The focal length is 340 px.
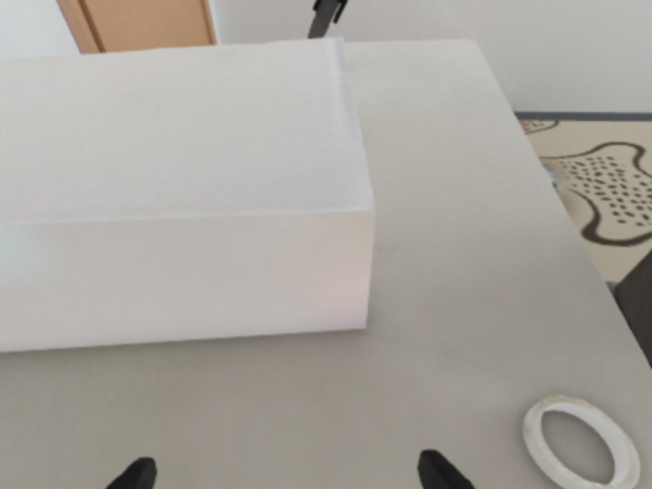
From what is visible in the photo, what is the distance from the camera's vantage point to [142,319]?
8.08 inches

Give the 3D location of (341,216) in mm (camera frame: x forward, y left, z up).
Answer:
(152, -6, 13)

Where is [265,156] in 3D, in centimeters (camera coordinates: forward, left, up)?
(17.9, 3.3, 4.7)

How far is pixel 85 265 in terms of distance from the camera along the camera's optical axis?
0.531ft

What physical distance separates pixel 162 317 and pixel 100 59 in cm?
24.6

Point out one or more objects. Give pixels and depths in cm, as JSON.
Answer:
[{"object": "clear tape roll", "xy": [615, 440], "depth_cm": 19.2}]

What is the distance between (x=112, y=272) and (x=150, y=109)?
0.373 ft

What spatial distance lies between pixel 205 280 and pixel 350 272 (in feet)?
0.260

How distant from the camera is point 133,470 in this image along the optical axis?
0.293ft

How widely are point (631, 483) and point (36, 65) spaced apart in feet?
1.623

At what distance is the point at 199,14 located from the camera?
156.6 cm

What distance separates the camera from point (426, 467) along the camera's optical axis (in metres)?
0.104

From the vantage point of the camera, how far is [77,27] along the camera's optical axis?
35.42 inches

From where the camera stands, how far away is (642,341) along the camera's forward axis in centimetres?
34.4

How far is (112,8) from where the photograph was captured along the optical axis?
1.016 m

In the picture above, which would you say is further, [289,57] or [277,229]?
[289,57]

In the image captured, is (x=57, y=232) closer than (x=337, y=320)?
Yes

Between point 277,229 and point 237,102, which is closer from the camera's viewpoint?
point 277,229
